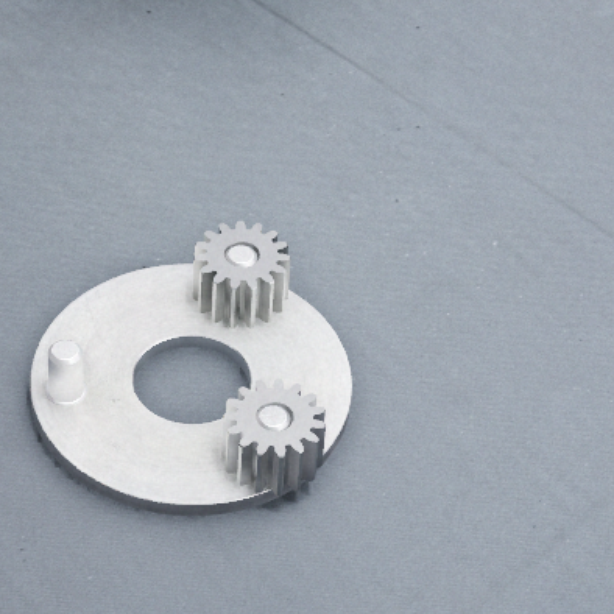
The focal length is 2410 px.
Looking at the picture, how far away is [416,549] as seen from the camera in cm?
98.3

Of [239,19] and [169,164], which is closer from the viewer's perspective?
[169,164]

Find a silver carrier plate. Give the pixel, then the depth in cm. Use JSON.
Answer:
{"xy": [172, 471], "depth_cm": 99.4}

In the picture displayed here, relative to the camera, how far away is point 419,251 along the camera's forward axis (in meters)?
1.101

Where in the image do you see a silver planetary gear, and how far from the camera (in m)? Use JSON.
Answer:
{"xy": [223, 299], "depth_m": 1.046}

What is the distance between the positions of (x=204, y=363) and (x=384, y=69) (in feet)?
0.708

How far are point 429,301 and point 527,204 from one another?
0.081 meters

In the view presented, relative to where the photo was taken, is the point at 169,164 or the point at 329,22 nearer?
the point at 169,164

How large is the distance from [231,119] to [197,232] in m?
0.079

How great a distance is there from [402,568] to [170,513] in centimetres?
9.8

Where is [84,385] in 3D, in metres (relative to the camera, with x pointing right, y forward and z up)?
(-0.094, 1.023, -0.033)

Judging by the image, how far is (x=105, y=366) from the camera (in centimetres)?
103.1

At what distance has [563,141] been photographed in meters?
1.158

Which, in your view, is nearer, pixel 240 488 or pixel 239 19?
pixel 240 488

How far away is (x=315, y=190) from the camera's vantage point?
112.5 centimetres

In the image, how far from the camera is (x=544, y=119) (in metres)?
1.168

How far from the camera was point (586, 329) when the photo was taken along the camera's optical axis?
1.073m

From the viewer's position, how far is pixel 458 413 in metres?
1.035

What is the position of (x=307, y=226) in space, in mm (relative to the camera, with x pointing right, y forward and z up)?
(0, 1108, 37)
